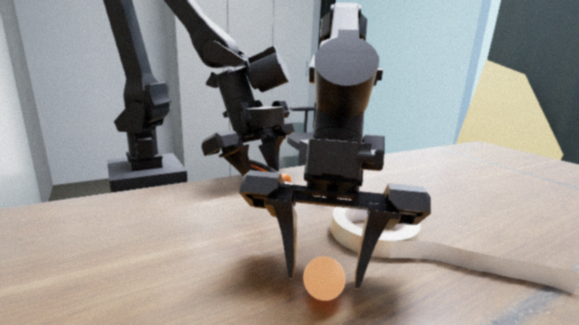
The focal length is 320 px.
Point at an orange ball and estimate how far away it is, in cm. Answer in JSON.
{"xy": [318, 274], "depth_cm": 29.7}
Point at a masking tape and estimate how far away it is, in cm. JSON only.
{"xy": [399, 245], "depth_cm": 38.2}
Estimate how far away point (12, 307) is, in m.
0.290
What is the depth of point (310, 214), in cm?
49.0
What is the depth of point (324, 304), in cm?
30.9
